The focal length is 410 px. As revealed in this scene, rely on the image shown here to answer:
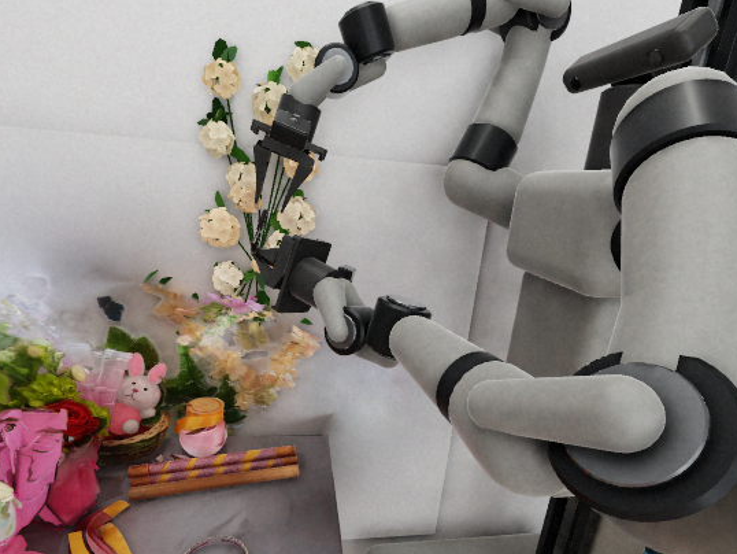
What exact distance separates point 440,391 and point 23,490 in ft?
1.480

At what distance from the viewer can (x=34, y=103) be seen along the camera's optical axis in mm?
640

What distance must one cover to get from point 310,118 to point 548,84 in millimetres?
463

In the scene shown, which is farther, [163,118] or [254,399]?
[254,399]

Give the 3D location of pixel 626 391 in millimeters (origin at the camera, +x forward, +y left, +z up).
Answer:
(181, -113, -52)

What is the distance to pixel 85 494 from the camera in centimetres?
52.2

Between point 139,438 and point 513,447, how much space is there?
61.2 cm

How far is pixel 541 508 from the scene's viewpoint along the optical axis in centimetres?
100.8

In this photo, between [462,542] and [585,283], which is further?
[462,542]

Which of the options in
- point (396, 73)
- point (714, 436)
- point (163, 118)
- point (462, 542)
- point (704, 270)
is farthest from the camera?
point (462, 542)

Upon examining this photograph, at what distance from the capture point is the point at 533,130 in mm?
786

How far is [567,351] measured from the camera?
499 mm

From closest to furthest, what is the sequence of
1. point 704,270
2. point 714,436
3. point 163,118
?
point 714,436
point 704,270
point 163,118

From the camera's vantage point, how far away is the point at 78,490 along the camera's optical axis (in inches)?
20.36

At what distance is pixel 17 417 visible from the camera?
0.433m

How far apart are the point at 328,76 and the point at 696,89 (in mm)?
385

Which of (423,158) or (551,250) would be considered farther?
(423,158)

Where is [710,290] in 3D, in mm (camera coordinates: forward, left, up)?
(213, -172, -9)

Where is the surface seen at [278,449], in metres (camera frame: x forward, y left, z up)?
(0.653, 0.150, -0.289)

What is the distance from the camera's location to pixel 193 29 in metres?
0.658

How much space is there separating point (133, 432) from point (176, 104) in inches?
20.97

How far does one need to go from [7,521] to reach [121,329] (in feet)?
1.270

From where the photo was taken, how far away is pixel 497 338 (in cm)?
87.2
